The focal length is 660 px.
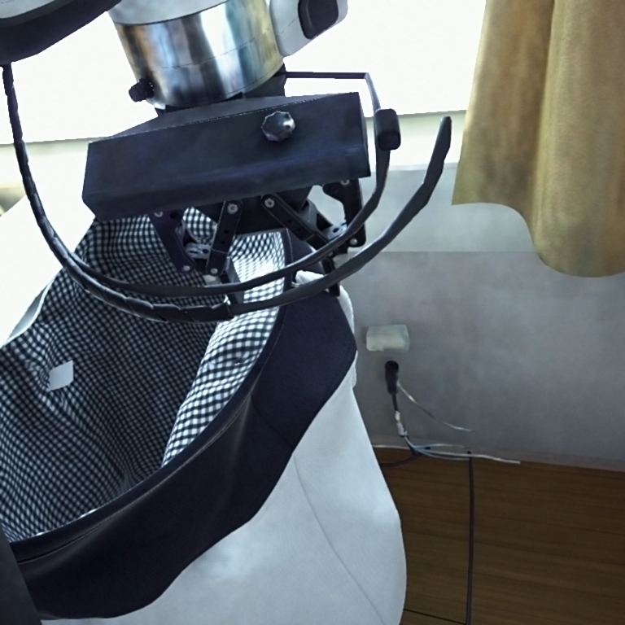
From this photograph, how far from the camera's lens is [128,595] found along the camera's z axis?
1.388 ft

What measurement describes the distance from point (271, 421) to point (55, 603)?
0.18 metres

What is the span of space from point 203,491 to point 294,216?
0.615 feet

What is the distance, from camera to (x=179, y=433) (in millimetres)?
464

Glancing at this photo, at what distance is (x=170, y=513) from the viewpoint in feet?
1.38

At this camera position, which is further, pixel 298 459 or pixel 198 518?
pixel 298 459

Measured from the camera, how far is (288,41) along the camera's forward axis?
1.190ft

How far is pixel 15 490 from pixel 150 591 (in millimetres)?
270

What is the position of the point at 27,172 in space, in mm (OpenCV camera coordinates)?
(-168, -83, 390)

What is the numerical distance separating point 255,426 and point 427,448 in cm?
97.2

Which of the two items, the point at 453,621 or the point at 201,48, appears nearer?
the point at 201,48

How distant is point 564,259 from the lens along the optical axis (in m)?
0.64

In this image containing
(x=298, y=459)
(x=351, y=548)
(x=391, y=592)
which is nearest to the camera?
(x=298, y=459)

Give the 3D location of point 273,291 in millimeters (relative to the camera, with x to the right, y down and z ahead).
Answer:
(-29, -16, 503)

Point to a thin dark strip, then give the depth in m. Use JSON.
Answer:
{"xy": [471, 520], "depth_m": 1.259}

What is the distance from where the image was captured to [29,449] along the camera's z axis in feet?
2.18

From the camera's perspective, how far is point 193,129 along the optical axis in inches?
12.89

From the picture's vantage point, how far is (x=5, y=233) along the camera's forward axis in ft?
2.05
